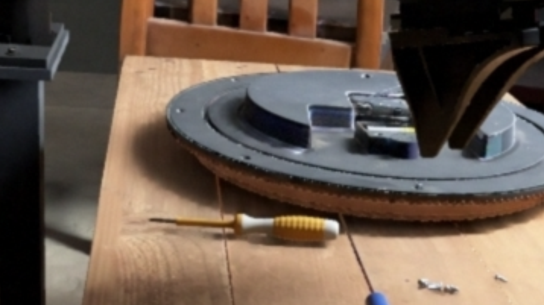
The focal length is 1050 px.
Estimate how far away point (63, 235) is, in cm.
185.9
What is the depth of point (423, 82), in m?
0.683
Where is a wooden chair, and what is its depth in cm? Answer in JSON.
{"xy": [169, 9], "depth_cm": 166.9}
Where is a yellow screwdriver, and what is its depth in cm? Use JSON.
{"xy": [309, 234], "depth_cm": 76.6}
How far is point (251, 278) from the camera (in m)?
0.706
